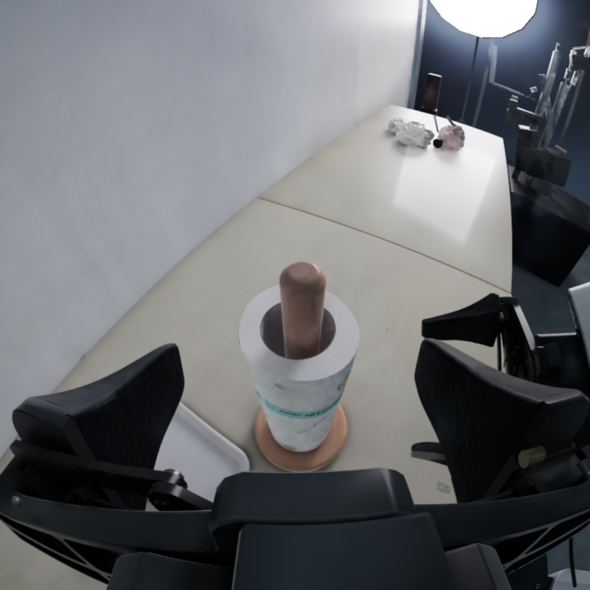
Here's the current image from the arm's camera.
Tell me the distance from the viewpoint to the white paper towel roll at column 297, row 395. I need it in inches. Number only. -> 7.7
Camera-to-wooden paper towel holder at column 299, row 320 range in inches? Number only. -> 6.8
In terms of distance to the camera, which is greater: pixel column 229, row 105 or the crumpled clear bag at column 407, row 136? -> crumpled clear bag at column 407, row 136
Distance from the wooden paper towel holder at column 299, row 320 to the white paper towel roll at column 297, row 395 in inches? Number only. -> 2.2
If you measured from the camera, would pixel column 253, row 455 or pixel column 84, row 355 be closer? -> pixel column 253, row 455
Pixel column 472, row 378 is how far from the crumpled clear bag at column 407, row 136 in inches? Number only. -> 46.4
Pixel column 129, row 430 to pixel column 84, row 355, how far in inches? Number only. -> 21.6
